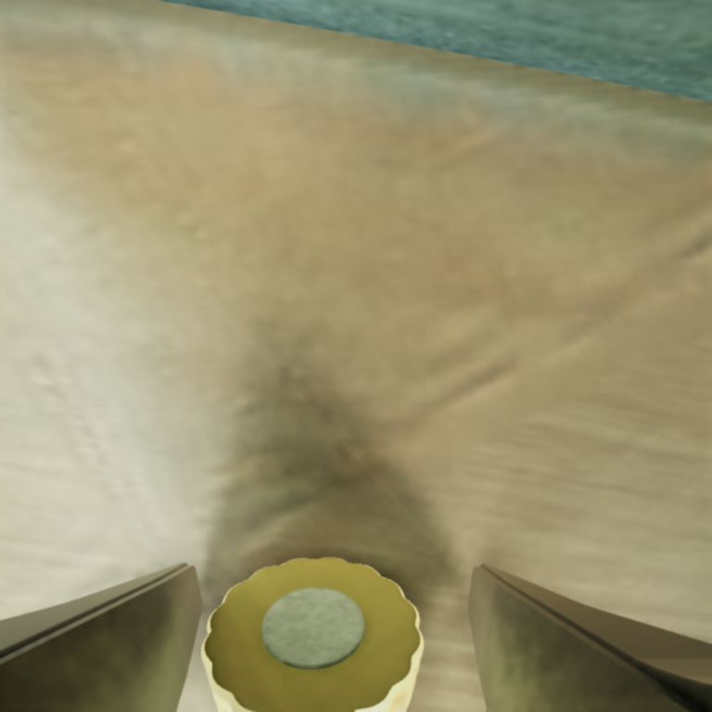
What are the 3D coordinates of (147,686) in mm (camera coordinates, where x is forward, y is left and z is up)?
(91, 29, -46)

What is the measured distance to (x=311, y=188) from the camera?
0.400 feet

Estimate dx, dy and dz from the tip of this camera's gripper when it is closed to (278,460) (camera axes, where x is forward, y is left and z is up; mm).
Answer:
(6, 11, 21)

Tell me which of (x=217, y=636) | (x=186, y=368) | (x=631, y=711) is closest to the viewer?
(x=631, y=711)

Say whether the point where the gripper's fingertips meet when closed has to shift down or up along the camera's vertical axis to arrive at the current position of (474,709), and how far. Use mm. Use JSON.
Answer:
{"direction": "down", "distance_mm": 27}

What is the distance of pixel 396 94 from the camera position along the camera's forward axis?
0.400 ft

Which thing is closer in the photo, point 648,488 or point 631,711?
point 631,711

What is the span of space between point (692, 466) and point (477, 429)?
0.042 m

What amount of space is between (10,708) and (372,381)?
0.257 feet

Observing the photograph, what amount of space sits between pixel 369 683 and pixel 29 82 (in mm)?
119

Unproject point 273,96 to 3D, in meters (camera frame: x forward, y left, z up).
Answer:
(0.121, 0.015, 0.048)

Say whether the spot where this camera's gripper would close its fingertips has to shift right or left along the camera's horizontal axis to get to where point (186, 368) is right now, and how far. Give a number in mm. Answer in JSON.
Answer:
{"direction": "left", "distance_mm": 28}

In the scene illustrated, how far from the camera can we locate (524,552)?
0.125 m

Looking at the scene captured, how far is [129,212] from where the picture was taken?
12.1 centimetres

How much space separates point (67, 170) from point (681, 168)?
115mm

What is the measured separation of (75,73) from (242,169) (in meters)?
0.035

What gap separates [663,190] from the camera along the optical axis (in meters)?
0.123

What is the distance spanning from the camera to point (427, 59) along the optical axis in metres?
0.123

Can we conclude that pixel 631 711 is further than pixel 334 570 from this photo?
No

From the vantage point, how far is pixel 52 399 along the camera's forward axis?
0.122m

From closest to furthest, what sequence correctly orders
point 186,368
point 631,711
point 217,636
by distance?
point 631,711, point 217,636, point 186,368

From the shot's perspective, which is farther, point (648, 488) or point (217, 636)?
point (648, 488)

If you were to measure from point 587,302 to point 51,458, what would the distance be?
0.105 metres

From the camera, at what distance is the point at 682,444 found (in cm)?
12.5

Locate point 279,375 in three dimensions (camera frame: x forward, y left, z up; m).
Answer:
(0.123, 0.014, -0.004)

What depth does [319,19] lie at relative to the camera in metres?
0.145

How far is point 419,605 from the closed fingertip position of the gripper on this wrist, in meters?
0.019
